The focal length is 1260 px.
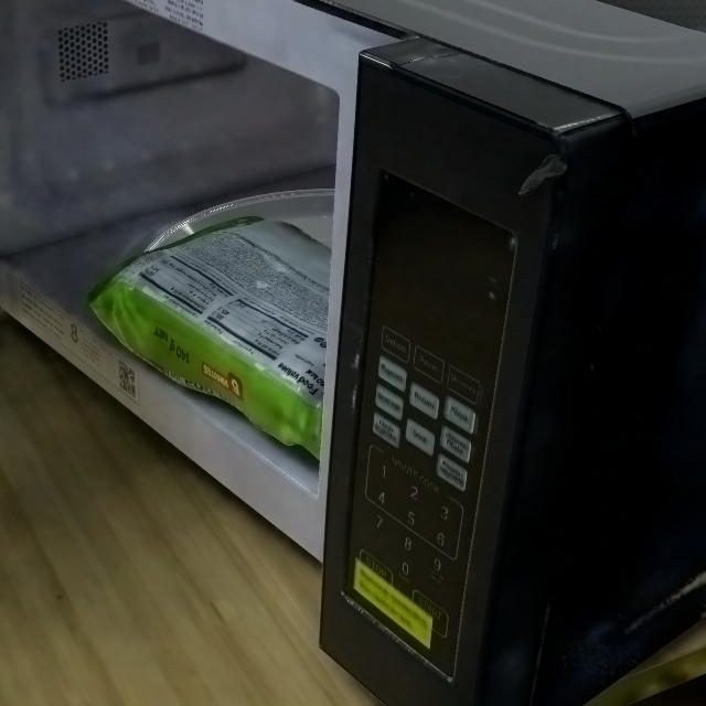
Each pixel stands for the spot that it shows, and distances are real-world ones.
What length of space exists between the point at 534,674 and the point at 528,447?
0.115 metres

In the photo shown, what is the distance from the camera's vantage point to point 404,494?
423 mm

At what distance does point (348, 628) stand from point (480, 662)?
0.071 meters

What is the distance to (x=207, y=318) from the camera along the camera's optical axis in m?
0.558

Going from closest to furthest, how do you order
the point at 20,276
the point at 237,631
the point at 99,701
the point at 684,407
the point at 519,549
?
the point at 519,549, the point at 684,407, the point at 99,701, the point at 237,631, the point at 20,276

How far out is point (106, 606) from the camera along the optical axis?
0.528m

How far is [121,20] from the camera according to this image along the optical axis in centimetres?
69.8

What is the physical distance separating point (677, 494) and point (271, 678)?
6.87 inches

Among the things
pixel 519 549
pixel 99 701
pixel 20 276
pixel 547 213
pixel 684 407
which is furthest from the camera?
pixel 20 276

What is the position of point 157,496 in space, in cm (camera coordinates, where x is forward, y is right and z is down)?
(59.5, -9.3, 6.8)

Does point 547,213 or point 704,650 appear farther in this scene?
point 704,650

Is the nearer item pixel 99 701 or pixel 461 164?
pixel 461 164

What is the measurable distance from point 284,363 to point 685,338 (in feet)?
0.603

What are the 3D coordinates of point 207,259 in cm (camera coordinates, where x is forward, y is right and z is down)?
(59.7, -6.9, -4.4)

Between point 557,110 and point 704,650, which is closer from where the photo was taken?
point 557,110

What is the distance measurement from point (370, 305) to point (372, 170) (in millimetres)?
46

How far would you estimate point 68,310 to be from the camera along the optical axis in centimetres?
64.5

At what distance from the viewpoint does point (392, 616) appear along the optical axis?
17.72 inches

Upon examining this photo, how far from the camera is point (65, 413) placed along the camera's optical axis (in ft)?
2.138

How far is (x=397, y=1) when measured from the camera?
1.385ft

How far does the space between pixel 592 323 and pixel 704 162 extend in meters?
0.058

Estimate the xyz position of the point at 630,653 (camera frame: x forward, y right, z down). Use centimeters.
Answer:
(49.1, 10.8, 11.7)

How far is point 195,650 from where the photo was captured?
50.9 cm
